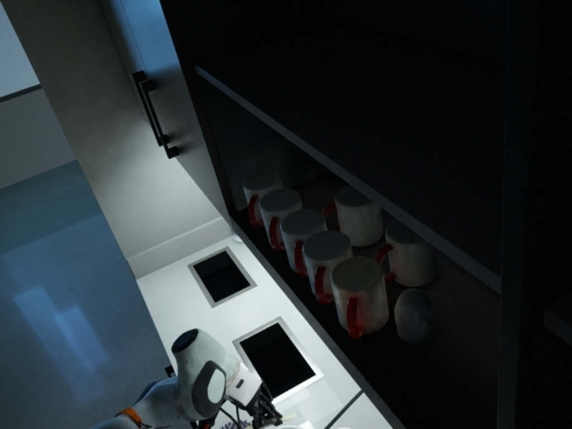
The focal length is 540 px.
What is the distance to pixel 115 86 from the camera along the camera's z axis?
1.845m

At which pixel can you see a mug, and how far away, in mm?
(347, 281), 826 mm

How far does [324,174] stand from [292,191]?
0.764 feet

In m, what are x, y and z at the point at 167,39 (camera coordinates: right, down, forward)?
(-0.227, -0.334, 1.038)

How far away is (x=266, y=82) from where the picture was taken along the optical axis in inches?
33.90

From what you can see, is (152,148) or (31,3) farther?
(152,148)

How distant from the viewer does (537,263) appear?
0.356 metres

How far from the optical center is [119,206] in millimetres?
2042

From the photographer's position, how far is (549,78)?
28.3cm

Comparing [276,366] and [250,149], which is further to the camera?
[276,366]

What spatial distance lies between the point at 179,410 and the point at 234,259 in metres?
1.114

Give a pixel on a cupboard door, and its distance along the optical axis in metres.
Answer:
(190,147), 1.312 metres

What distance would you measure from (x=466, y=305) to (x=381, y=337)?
148 mm

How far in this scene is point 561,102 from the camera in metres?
0.296

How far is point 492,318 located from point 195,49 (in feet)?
2.313

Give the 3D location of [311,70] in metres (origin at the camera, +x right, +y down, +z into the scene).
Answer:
(0.041, -0.229, 0.864)

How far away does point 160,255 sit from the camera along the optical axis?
7.192 ft

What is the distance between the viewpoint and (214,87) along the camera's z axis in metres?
1.074

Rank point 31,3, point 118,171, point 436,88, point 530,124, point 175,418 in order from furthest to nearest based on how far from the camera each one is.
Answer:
point 118,171 > point 31,3 > point 175,418 > point 436,88 > point 530,124

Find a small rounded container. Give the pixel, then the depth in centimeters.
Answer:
[409, 309], 79.3 centimeters
